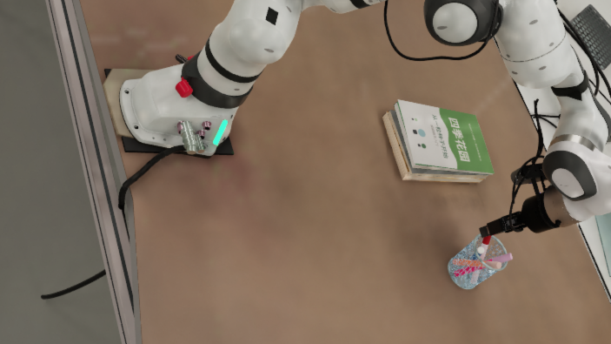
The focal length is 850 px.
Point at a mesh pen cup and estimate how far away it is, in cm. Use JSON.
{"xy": [462, 284], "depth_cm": 187.9}
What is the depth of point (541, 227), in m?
1.694
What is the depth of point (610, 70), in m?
2.679
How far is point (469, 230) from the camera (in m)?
1.976
